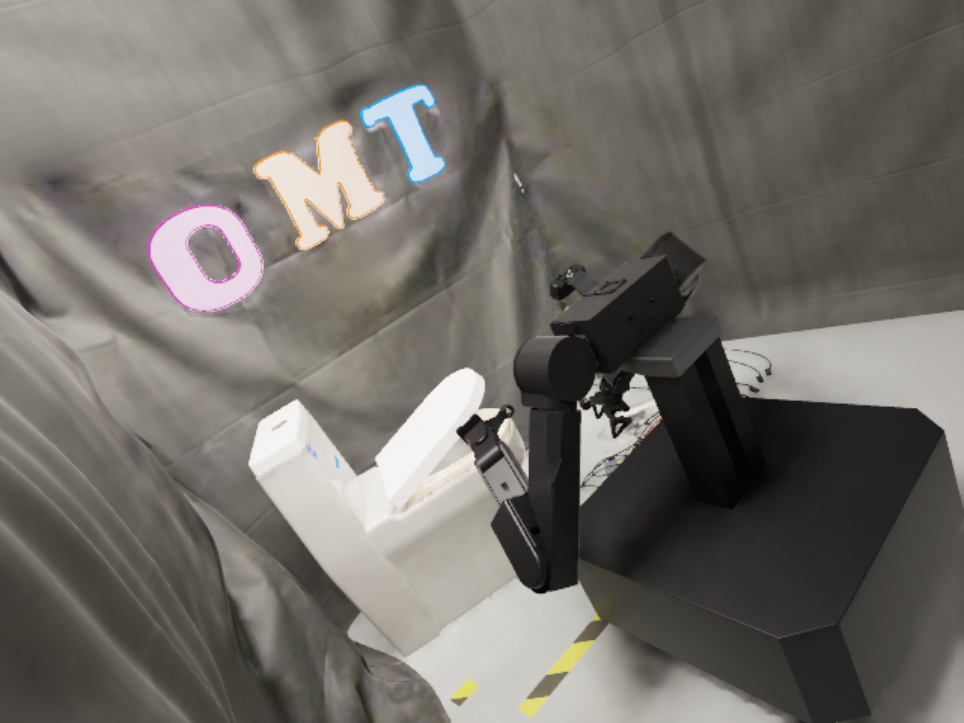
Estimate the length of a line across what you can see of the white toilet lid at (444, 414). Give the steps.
Real size ≈ 39.1 cm
Opposite edges: (384, 487), (478, 374)
Size in the image = √((478 − 384)² + (487 − 374)²) = 147 px
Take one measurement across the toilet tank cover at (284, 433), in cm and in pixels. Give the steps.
Real size ≈ 16.8 cm
Opposite edges: (250, 455), (307, 420)
Size in the image = √((307 − 250)² + (455 − 420)²) = 67 px
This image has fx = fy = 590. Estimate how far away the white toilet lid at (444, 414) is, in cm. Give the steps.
Depth = focal length × real size / size in the image = 590 × 39.1 / 147 = 156.9 cm
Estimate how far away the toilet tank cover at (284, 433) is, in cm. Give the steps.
Depth = focal length × real size / size in the image = 590 × 16.8 / 67 = 147.9 cm
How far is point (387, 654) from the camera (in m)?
1.637
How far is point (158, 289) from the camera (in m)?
1.632
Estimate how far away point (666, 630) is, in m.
1.150
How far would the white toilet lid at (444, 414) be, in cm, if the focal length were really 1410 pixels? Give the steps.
Depth = focal length × real size / size in the image = 1410 × 39.1 / 147 = 375.0 cm
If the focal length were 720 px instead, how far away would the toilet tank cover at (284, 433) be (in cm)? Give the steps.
Depth = focal length × real size / size in the image = 720 × 16.8 / 67 = 180.5 cm
